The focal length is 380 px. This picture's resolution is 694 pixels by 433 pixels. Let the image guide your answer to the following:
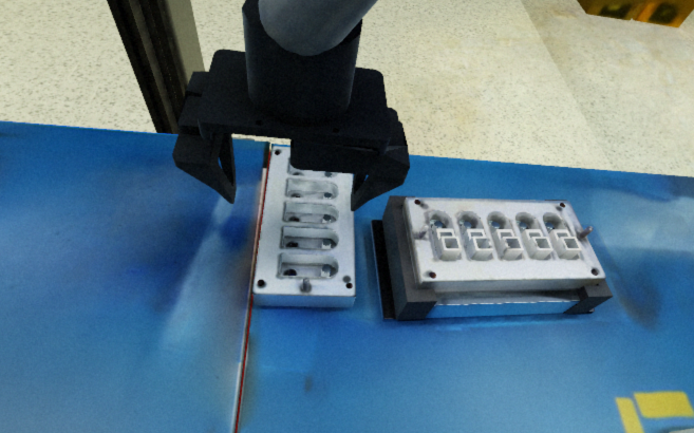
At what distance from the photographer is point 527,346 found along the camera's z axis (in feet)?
1.05

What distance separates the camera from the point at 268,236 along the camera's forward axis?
0.33 m

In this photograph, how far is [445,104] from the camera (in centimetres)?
193.6

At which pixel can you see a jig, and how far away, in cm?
(393, 294), 32.4 cm

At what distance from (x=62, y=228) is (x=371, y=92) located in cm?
28.5

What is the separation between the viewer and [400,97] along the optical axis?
6.299 ft

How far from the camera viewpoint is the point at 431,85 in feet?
6.61

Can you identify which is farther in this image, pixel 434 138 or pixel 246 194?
pixel 434 138

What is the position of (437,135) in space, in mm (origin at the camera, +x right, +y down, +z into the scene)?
(430, -378, 1790)

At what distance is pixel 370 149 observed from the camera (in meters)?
0.21

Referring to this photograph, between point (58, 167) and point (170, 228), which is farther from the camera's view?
point (58, 167)

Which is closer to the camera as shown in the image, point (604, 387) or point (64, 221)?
point (604, 387)

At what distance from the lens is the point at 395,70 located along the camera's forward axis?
205.0 centimetres

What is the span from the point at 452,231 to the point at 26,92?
77.35 inches

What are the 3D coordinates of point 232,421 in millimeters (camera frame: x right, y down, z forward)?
(-77, 141, 266)

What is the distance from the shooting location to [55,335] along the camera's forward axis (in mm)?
287

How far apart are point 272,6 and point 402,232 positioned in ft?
0.67

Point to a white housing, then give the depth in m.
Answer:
[445,241], 0.300 m

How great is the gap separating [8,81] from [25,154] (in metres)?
1.73
